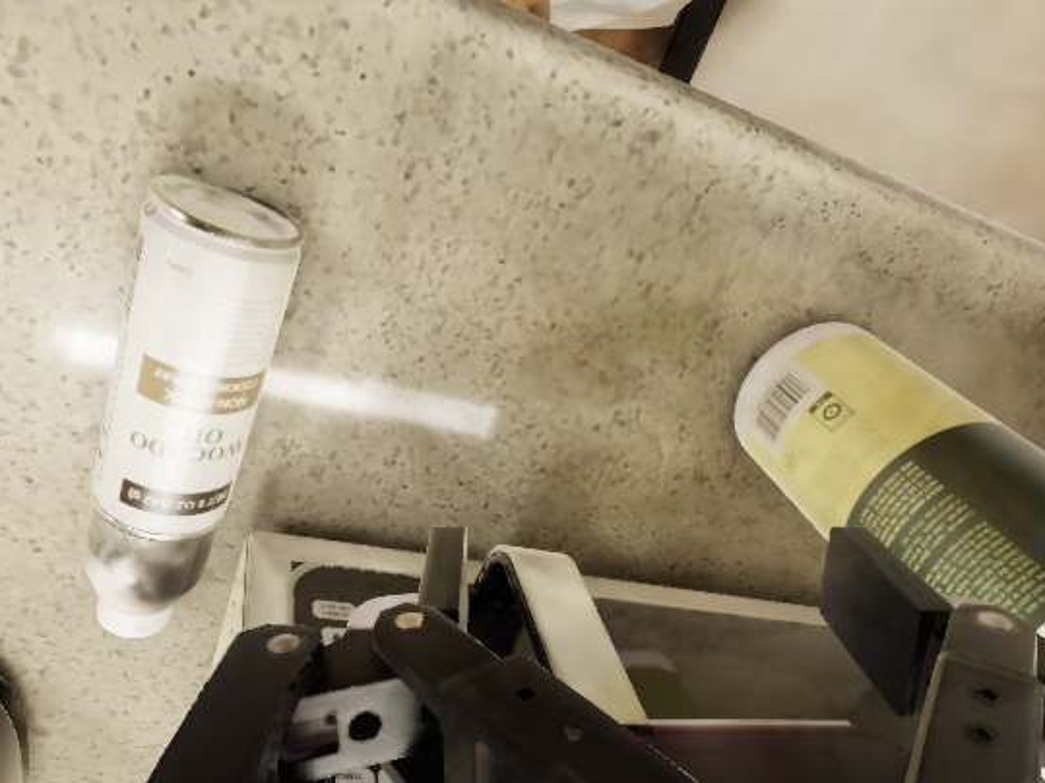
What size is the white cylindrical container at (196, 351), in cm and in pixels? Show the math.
Actual size: about 19.7 cm
Edge pixels: (128, 637), (232, 186)
Apparent size = sqrt((232 - 128)^2 + (637 - 186)^2) = 463 px
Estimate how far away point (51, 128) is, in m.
0.253
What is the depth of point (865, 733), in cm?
9.6
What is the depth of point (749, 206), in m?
0.332
